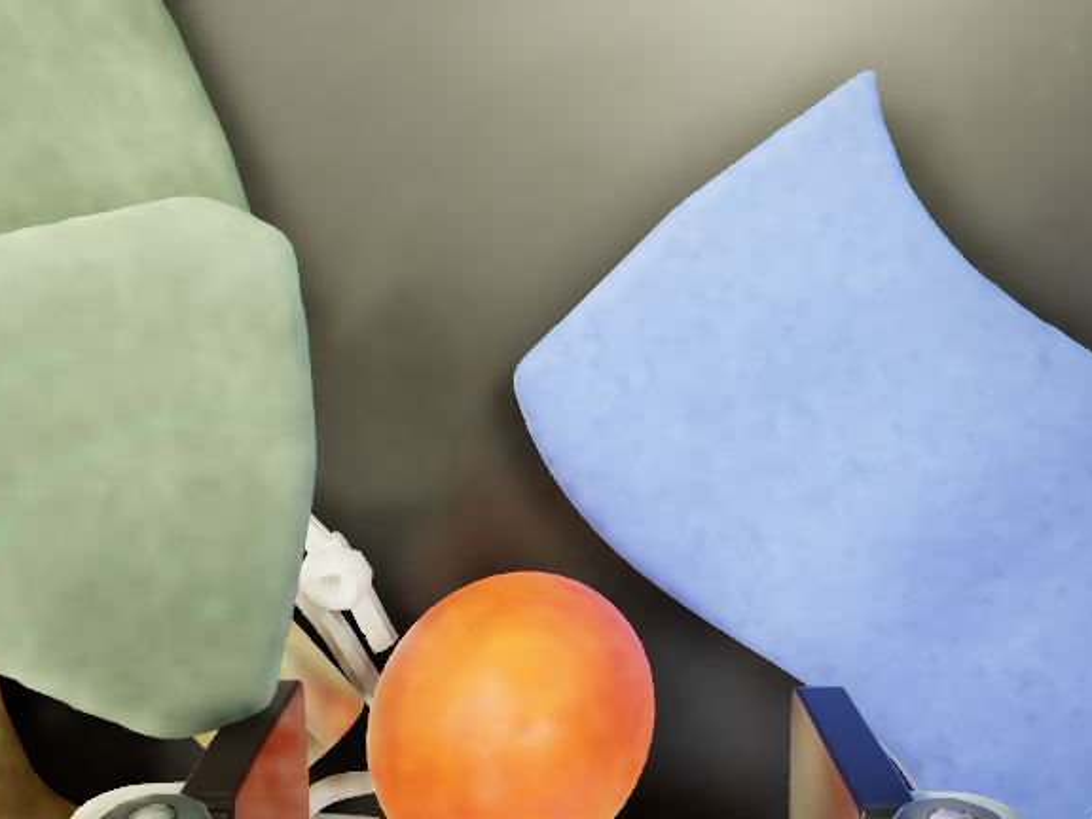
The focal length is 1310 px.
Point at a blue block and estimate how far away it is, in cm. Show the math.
Pixel: (926, 539)
Edges: (754, 651), (1078, 344)
Span in the image = sqrt((1078 - 754)^2 + (651 - 344)^2) = 446 px
Physical span: about 6.6 cm
Distance = focal length * physical span / span in the image = 1310 * 6.6 / 446 = 19.4 cm
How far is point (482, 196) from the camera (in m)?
0.205
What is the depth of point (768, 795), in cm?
22.3
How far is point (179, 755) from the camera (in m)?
0.222
